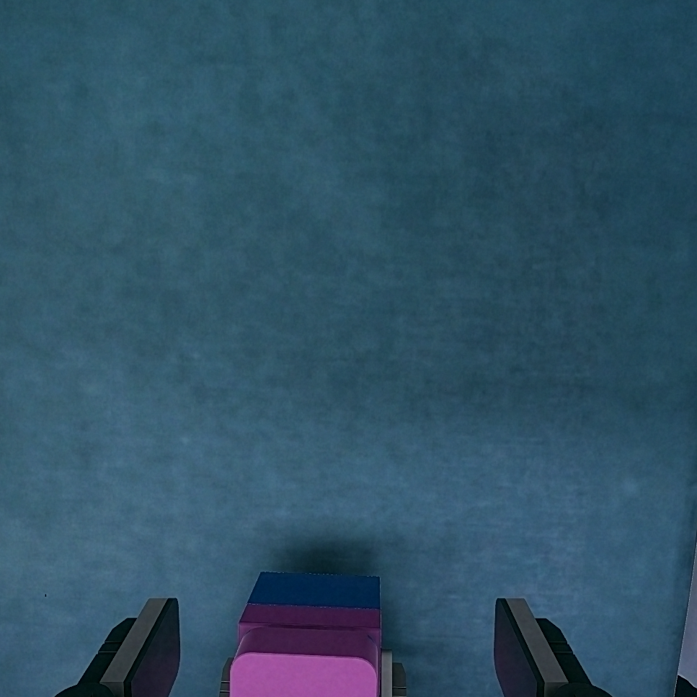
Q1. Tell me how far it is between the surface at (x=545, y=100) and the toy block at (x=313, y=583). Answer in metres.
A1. ~0.269 m

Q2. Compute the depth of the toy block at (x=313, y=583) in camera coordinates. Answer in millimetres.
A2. ~318 mm

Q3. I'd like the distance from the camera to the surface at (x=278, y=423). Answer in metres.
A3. ~0.342 m

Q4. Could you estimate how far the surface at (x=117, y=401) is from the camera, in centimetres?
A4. ~34.1 cm

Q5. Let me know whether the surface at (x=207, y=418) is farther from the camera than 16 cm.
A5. yes

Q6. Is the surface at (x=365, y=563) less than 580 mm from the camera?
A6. yes

